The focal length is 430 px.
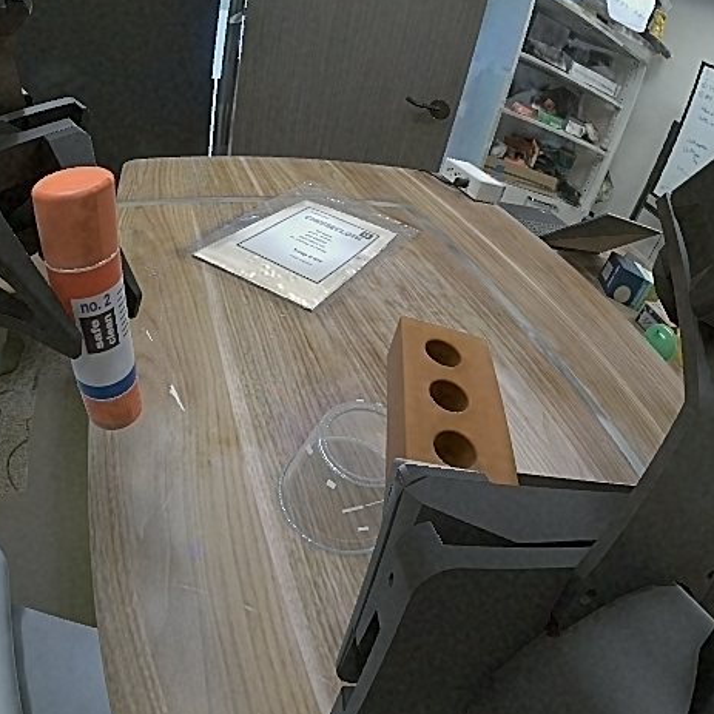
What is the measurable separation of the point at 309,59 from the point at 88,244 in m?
1.777

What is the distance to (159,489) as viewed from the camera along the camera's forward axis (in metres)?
0.241

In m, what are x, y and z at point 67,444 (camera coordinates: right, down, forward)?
(-0.898, 0.269, 1.100)

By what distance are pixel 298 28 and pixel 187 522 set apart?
1.811m

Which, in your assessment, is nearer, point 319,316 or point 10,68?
point 10,68

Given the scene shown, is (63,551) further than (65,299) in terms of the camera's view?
Yes

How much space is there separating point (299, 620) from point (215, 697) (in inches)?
2.57

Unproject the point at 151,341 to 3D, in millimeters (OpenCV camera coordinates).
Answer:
(-173, -14, 334)

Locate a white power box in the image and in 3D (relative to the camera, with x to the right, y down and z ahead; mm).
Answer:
(484, 195), at (268, -331, 817)

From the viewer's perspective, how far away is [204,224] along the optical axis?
19.79 inches

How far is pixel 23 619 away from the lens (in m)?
0.332

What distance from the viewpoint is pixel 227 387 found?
0.318m

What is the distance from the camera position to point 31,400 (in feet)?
3.836

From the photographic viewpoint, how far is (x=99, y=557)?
19.7 centimetres

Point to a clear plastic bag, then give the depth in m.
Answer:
(292, 238), 0.501 m

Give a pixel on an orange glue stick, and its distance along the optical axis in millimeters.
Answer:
[104, 286], 118 millimeters

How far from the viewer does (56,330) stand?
0.116 meters

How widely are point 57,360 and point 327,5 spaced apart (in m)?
1.724

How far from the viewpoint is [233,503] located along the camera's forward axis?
0.818 ft

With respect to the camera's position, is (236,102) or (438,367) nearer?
(438,367)
